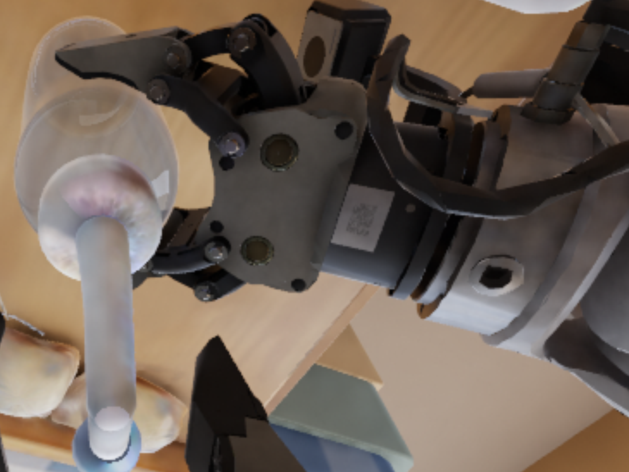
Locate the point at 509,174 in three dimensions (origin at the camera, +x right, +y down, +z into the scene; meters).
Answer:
(0.050, -0.014, 0.198)

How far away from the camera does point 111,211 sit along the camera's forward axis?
17.1 centimetres

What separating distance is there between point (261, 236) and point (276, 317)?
0.246m

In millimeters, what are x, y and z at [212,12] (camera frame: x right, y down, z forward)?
(-61, -120, 330)

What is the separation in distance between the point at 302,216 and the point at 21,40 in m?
0.201

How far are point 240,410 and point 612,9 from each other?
0.151 metres

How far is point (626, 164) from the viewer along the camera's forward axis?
0.142m

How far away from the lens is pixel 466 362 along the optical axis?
1767 millimetres

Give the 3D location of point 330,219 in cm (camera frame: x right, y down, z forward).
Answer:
(0.2, -0.4, 21.0)

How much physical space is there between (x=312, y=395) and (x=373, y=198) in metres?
0.626

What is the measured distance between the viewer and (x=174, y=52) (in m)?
0.203

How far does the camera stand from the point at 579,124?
0.697ft

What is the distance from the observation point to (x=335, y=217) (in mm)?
207

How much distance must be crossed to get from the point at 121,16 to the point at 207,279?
0.544ft

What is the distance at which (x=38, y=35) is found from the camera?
0.296 meters

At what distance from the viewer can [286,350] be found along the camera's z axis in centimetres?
48.1

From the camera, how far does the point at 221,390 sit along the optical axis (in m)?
0.112
